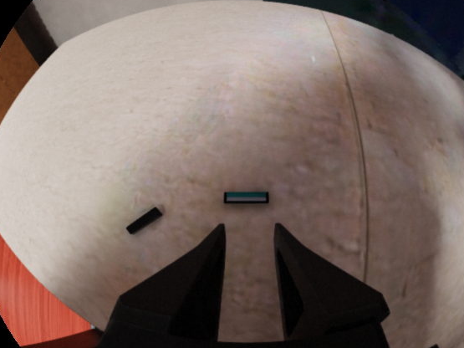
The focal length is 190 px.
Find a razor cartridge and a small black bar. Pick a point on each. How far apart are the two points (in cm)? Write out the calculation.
Razor cartridge: pixel (247, 197), depth ≈ 17.3 cm
Small black bar: pixel (135, 227), depth ≈ 16.0 cm
Offset across the image ≈ 11.0 cm
Depth offset = 17.3 − 16.0 = 1.3 cm
Distance = √(offset across the image² + depth offset²) = √(11.0² + 1.3²) = 11.1 cm
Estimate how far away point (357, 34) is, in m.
0.334
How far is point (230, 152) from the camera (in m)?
0.195
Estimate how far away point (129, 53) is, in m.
0.293
